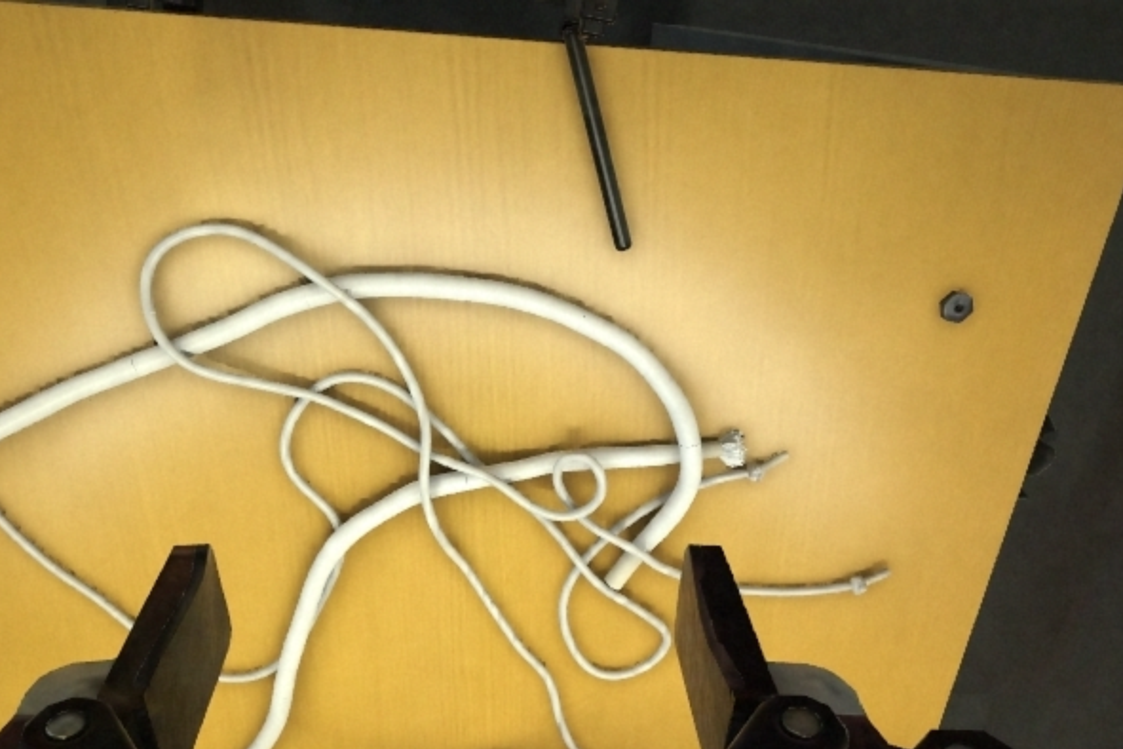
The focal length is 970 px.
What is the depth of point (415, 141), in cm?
53.4
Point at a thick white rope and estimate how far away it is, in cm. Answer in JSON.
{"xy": [310, 599], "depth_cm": 63.6}
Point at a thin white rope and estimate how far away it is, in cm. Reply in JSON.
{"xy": [426, 434], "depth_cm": 58.4}
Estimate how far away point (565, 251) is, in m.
0.567
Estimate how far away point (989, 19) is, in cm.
146.5
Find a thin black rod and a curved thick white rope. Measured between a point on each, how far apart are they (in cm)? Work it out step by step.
Thin black rod: at (599, 158), depth: about 53.6 cm
Curved thick white rope: at (515, 297), depth: about 56.2 cm
Difference in the image plane: about 8.5 cm
Depth difference = 56.2 - 53.6 = 2.6 cm
Total distance = sqrt(difference in the image plane^2 + depth difference^2) = sqrt(8.5^2 + 2.6^2) = 8.9 cm
